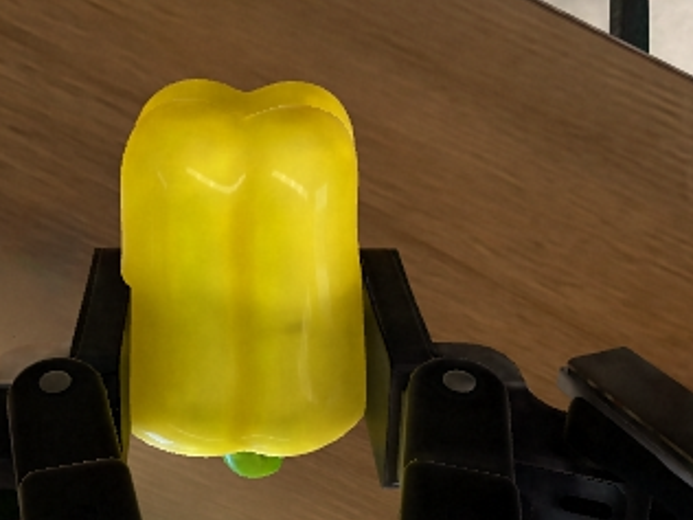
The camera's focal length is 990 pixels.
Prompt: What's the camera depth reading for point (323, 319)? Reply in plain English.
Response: I'd say 15.3 centimeters.

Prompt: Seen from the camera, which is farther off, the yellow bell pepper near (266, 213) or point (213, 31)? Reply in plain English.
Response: My answer is point (213, 31).

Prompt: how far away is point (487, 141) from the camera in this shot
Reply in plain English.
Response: 26.8 centimeters from the camera.

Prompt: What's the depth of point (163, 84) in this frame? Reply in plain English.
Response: Depth: 24.9 centimeters.

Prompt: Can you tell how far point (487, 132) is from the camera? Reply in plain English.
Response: Maybe 26.7 centimeters.

